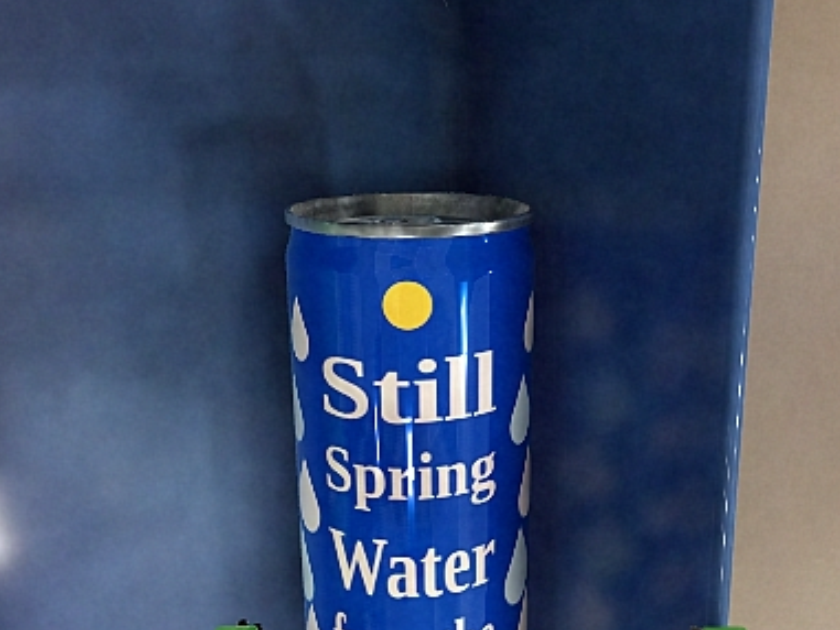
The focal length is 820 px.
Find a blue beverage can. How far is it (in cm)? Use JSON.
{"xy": [395, 404], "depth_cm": 15.7}
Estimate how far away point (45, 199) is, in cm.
17.0
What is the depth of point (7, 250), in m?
0.169
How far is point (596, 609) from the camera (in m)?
0.177
